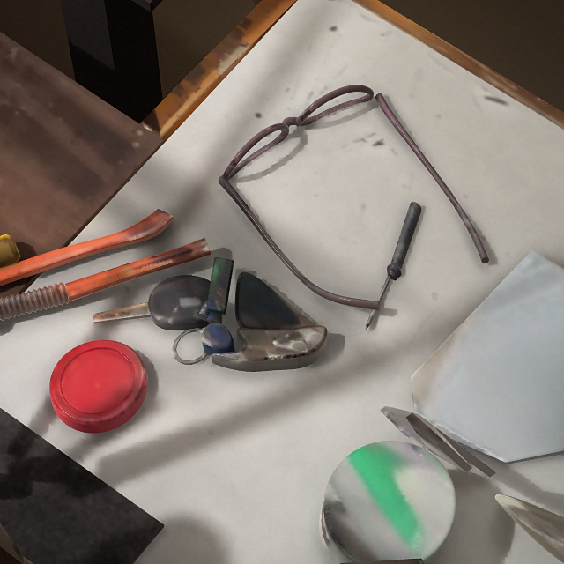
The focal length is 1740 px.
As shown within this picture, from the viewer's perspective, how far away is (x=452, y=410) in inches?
47.59

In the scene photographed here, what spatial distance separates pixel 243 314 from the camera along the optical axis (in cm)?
123.2

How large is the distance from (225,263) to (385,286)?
117mm

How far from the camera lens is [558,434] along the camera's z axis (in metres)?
1.198

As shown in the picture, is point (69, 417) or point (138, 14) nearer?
point (69, 417)

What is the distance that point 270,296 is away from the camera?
4.065 feet

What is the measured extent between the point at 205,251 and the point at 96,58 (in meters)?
0.378

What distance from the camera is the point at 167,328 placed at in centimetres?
124.2

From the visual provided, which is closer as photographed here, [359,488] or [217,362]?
[359,488]

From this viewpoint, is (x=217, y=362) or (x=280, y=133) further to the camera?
(x=280, y=133)

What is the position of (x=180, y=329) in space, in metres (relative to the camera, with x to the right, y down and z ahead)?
(-0.073, 0.034, 1.242)

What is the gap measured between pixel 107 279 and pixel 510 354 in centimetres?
29.1

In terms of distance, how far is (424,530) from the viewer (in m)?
1.124

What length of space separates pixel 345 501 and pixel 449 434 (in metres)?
0.109

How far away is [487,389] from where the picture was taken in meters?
1.214

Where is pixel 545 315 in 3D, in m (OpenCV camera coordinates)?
(0.188, 0.023, 1.238)

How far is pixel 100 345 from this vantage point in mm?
1224
